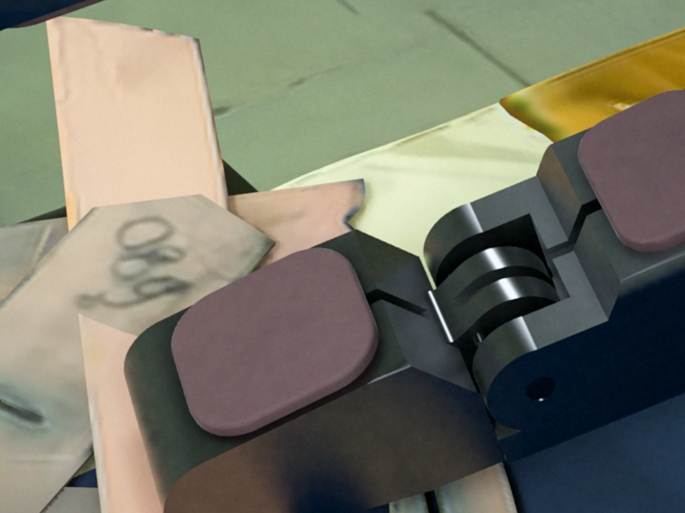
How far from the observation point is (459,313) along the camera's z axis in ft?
1.304

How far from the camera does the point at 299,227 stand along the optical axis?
1.536 feet

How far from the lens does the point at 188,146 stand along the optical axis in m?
0.479

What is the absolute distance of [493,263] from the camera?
15.70 inches

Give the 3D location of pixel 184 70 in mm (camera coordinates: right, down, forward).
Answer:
(-31, -37, 499)

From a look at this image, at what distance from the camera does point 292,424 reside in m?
0.383

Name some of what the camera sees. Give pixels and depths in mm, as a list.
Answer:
- light tan strip [108, 129]: 481 mm

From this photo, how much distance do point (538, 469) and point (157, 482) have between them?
71 mm

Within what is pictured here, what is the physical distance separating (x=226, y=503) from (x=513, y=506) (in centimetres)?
5.1

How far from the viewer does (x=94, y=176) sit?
470mm

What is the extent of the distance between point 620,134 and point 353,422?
0.062 meters

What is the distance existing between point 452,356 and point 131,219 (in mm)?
91

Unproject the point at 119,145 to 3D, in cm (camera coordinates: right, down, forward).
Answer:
(-4.2, -2.1, 47.7)

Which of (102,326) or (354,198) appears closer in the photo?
(102,326)

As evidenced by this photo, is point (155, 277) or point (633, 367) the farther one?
point (155, 277)

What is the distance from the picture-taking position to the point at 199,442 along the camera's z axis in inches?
15.23

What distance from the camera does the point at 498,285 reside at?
1.296 feet
